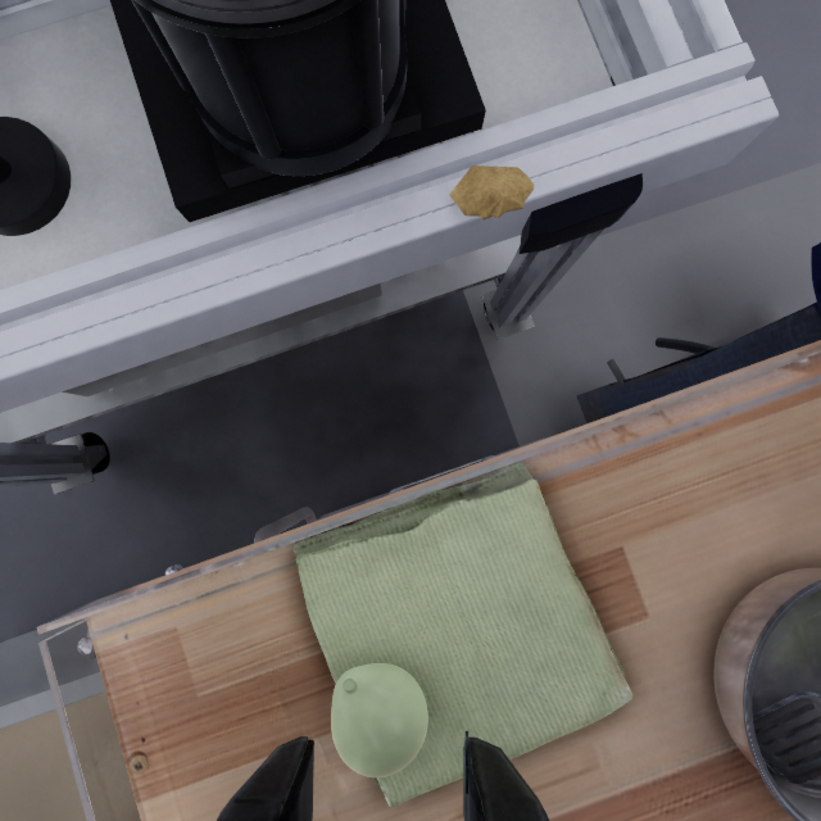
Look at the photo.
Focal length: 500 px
To line up with point (216, 114), the gripper must shift left.
To line up with point (7, 154), the gripper must shift left.
To line up with point (21, 1), the gripper must shift left.
The gap between the jaw tips and the light green fruit is about 2 cm.
The remaining forward travel before the fingers are even with point (21, 1) is 7 cm.
